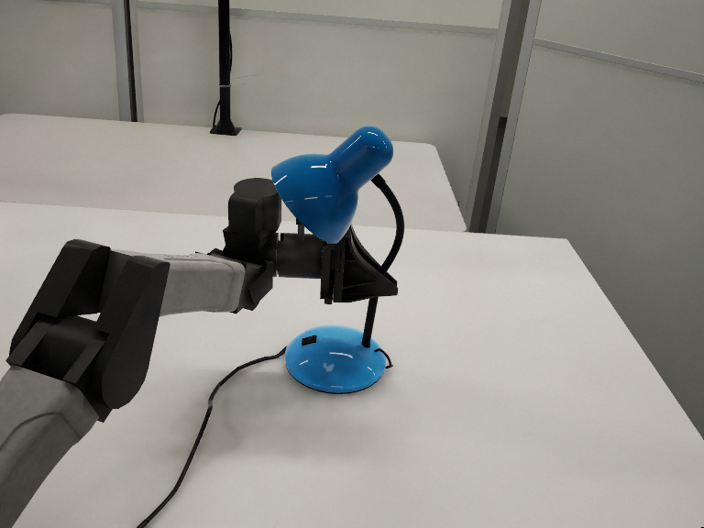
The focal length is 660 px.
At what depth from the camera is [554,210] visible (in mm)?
1870

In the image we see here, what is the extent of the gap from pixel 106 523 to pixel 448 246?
2.715 feet

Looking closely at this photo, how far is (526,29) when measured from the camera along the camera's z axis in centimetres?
178.5

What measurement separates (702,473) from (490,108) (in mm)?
1329

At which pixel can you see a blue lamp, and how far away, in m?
(304, 176), 0.726 m

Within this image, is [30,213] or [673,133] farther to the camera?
[673,133]

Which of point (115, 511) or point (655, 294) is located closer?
point (115, 511)

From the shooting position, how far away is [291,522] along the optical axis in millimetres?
693

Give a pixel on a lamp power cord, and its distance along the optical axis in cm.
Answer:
(263, 358), 92.9 cm

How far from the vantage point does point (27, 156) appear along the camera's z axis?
1.559m

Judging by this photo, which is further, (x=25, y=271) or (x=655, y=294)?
(x=655, y=294)

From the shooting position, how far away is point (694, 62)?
4.902ft

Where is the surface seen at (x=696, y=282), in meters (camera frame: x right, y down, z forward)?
(0.839, 0.046, 1.619)

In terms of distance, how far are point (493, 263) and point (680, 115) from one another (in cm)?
66.9

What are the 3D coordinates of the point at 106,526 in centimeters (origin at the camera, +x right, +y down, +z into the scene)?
(-24.8, 26.5, 67.1)

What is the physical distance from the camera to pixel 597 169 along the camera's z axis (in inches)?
68.46

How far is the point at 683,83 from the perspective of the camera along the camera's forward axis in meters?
1.523

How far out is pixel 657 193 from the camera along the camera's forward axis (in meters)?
1.634

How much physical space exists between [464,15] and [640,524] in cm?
144.6
